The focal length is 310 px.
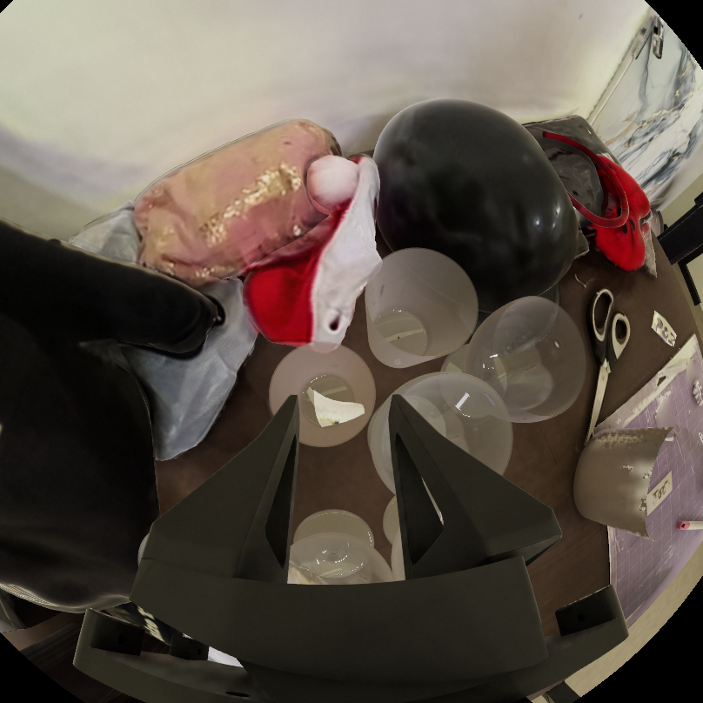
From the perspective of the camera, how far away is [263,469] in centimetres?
6.8

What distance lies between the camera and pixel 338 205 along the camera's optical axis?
220 mm

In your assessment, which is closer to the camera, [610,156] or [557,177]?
[557,177]

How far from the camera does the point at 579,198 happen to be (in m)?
0.276

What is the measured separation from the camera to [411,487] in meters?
0.101

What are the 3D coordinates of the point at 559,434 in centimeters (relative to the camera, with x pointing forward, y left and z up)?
(25.2, -20.4, -8.5)

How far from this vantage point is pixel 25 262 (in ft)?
0.319

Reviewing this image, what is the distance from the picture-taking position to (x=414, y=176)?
8.05 inches

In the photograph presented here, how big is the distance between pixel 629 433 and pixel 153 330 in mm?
402

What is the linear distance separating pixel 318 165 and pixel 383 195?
0.062m

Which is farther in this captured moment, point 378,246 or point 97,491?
point 378,246

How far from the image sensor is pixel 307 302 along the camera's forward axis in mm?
212

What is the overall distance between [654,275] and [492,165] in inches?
14.41

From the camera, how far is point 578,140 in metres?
0.280

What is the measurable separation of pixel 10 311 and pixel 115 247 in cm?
14.1

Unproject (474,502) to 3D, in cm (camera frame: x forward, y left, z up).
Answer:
(5.7, -2.6, -3.2)

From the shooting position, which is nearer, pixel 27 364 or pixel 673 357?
pixel 27 364
